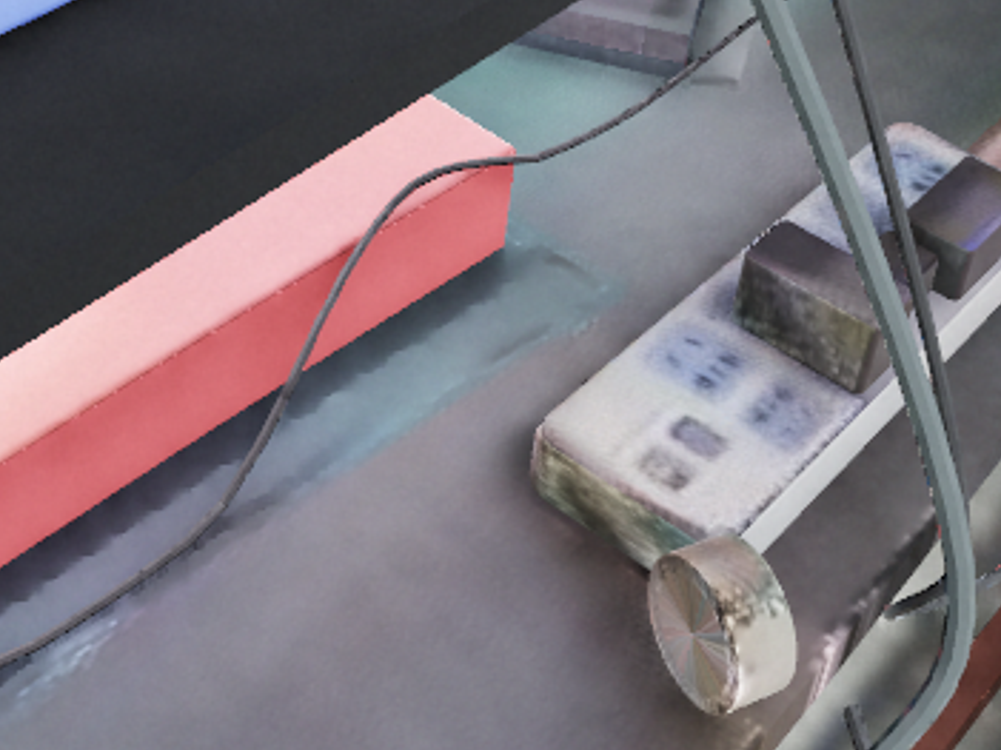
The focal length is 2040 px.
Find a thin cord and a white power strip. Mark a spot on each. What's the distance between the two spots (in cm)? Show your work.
Thin cord: pixel (238, 480), depth ≈ 74.8 cm
White power strip: pixel (654, 491), depth ≈ 74.8 cm
Difference in the image plane ≈ 15.3 cm
Depth difference = 74.8 - 74.8 = 0.0 cm
Distance = sqrt(difference in the image plane^2 + depth difference^2) = sqrt(15.3^2 + 0.0^2) = 15.3 cm
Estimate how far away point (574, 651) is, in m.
0.726
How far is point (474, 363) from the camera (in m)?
0.833
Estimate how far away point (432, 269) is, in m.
0.856
